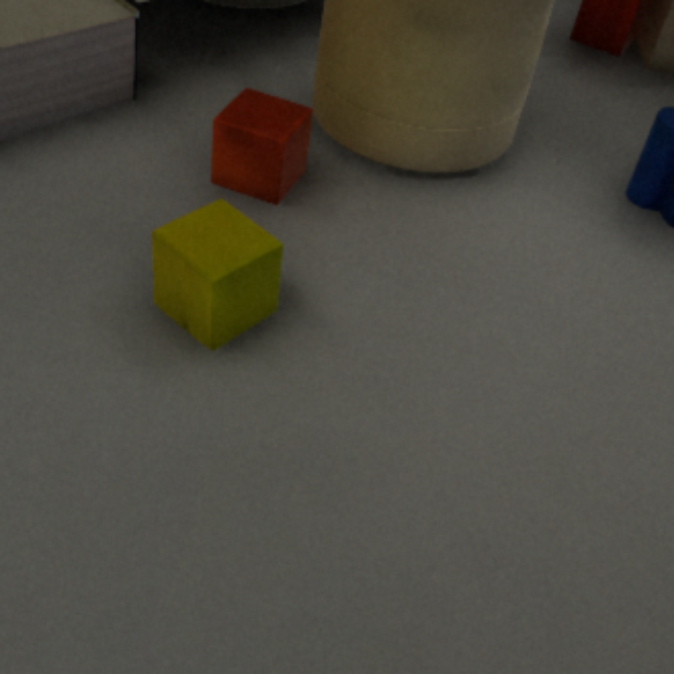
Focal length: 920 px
Taking depth into account, the red block at [273, 134] and point [361, 470] are 137 mm apart.
Relative to the camera, the yellow block at [193, 261] sits at a depth of 279 mm.
The distance separating point [287, 408] and the yellow block at [193, 261] is roughly 54 mm.
Measured from the camera, the blue block at [672, 162] is 370 mm away.
